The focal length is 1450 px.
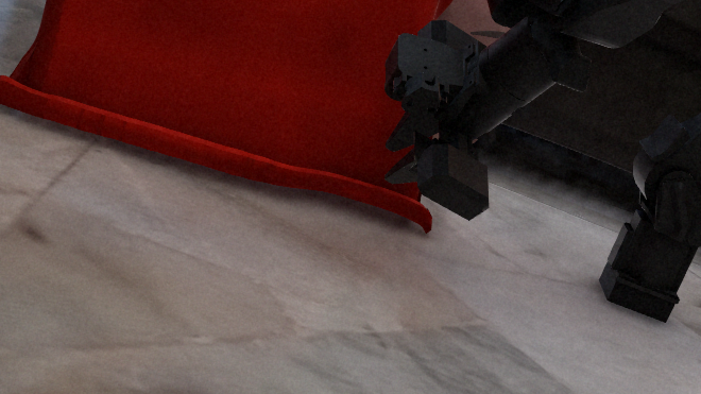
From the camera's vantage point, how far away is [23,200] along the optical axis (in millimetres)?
1040

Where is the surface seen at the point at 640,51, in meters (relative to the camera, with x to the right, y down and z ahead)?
(0.329, -0.165, 1.629)

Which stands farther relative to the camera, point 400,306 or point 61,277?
point 400,306

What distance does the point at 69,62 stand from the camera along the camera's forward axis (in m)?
1.23

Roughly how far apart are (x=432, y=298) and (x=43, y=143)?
335mm

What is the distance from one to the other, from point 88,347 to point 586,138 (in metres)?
0.93

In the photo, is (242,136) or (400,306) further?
(242,136)

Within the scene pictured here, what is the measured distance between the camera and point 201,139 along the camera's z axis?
124.1 centimetres

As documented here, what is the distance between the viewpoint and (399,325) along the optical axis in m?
1.09

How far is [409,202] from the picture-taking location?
1.32 meters

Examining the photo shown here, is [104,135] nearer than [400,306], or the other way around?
[400,306]

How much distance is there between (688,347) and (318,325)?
445 millimetres

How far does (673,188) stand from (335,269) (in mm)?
347

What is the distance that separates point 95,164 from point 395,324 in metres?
0.28

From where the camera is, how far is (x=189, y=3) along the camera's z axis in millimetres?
1253

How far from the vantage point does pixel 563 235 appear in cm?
153.1

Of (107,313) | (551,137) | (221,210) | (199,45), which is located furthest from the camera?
(551,137)

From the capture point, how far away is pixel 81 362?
2.745 ft

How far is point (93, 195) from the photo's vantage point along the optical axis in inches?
43.39

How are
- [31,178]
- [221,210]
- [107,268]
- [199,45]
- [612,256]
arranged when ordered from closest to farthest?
[107,268] < [31,178] < [221,210] < [199,45] < [612,256]

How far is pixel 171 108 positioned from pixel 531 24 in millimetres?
326

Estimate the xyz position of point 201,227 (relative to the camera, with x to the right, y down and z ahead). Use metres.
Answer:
(-0.115, 0.024, 1.125)

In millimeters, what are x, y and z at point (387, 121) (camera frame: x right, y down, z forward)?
(33, -69, 1323)
